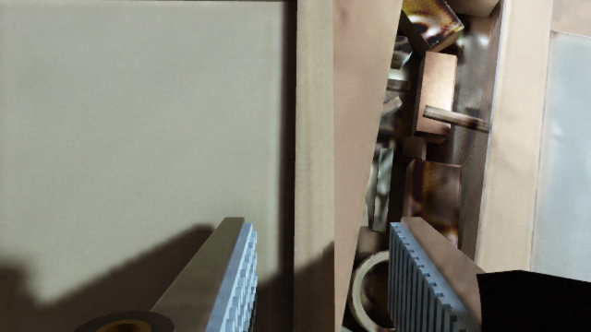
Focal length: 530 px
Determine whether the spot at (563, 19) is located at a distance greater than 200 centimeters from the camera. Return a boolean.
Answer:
false
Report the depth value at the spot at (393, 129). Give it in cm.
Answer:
34.1 centimeters
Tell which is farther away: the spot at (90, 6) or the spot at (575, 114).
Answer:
the spot at (575, 114)
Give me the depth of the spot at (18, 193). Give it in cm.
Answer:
14.5 centimeters
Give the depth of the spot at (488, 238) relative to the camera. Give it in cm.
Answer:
25.2 centimeters
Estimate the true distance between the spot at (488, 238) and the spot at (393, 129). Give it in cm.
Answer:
11.1 centimeters
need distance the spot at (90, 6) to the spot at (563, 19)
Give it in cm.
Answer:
119.8 centimeters
